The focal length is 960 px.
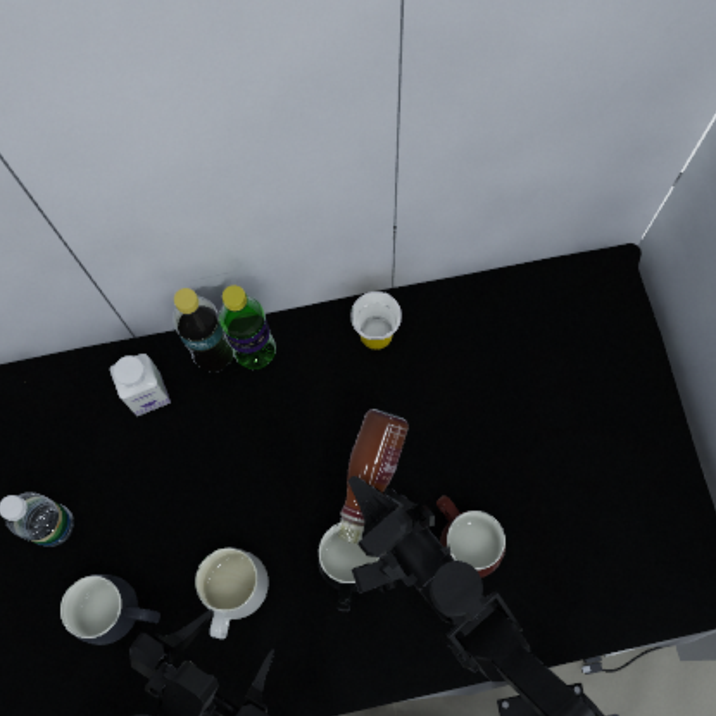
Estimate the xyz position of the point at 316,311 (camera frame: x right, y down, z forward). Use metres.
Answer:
(-0.064, -0.074, 1.516)

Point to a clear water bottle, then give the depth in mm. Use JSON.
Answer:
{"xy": [38, 516], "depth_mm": 1294}

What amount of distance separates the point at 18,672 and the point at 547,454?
80.6 centimetres

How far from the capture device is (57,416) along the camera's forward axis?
1474 millimetres

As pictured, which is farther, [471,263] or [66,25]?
[471,263]

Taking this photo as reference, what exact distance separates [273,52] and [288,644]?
82.8 centimetres

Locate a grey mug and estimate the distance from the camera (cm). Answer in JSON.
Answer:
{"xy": [85, 602], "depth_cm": 138.4}

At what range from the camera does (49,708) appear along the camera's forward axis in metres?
1.349

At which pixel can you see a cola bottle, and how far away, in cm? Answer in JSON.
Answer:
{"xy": [188, 318], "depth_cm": 129.3}

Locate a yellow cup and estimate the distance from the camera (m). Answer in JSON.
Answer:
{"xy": [376, 316], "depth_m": 1.498}

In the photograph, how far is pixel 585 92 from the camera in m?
1.077

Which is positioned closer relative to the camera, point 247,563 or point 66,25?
point 66,25

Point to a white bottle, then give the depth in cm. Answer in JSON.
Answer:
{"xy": [140, 382], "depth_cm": 137.1}

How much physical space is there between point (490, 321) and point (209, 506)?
51.1 cm

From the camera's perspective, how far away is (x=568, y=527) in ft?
4.606

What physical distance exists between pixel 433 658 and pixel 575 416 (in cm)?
41.1

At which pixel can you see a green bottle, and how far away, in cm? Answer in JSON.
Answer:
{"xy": [247, 344], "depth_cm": 135.9}

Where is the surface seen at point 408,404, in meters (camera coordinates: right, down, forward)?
(0.077, 0.071, 1.466)

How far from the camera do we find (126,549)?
1.411m

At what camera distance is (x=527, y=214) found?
4.475ft

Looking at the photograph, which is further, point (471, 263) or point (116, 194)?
point (471, 263)

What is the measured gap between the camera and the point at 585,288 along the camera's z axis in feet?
4.978

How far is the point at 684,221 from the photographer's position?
1.366 m
